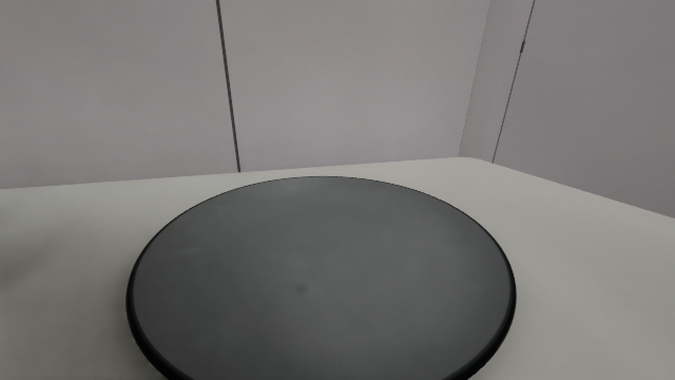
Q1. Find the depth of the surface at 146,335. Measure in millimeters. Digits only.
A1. 98

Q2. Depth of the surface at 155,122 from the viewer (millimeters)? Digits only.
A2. 322

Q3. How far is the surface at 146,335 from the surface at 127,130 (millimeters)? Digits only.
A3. 316

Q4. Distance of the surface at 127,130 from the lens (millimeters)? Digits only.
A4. 315

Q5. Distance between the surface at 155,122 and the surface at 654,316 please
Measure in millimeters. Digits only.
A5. 473

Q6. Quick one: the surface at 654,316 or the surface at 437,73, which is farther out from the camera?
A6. surface at 437,73

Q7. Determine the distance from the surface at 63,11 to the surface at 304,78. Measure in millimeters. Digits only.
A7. 258

